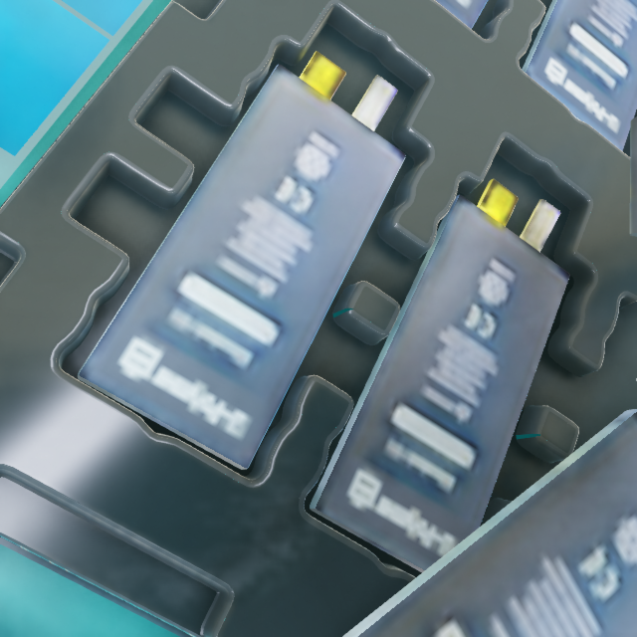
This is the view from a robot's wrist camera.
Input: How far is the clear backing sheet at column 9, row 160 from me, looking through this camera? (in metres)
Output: Roughly 0.166 m from the viewpoint.
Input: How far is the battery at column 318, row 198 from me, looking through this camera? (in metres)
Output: Roughly 0.177 m from the viewpoint.
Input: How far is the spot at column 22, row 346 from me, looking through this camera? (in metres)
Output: Roughly 0.139 m from the viewpoint.
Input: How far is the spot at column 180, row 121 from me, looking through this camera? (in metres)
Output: Roughly 0.172 m from the viewpoint.
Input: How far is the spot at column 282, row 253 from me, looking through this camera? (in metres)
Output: Roughly 0.170 m from the viewpoint.
